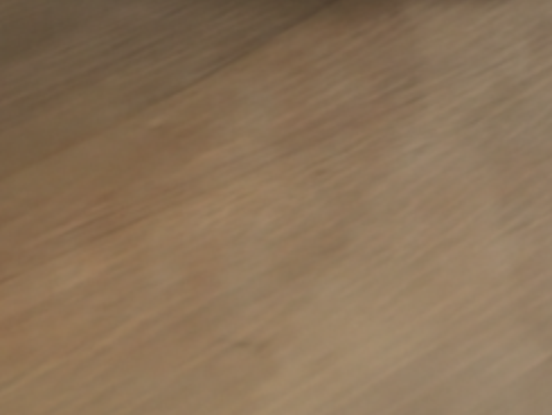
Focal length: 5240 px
[request] depth from camera for the spot at (210, 274)
[reply] 32 inches
[request] If I drew a straight line from the spot at (210, 274) to the spot at (48, 382), how long would it be?
[reply] 3 inches
[request] Of the spot at (127, 19) and the spot at (197, 357), which is a longer way from the camera?
[reply] The spot at (127, 19)
[request] Need the farther of the spot at (64, 251) and the spot at (287, 82) from the camera.
[reply] The spot at (287, 82)
[request] Quick sanity check: the spot at (363, 242) more than 50 inches out from the camera? (yes/no)
[reply] No
[request] Tell me how far into the scene the spot at (48, 382) sits, measured from the camera.
[reply] 30 inches
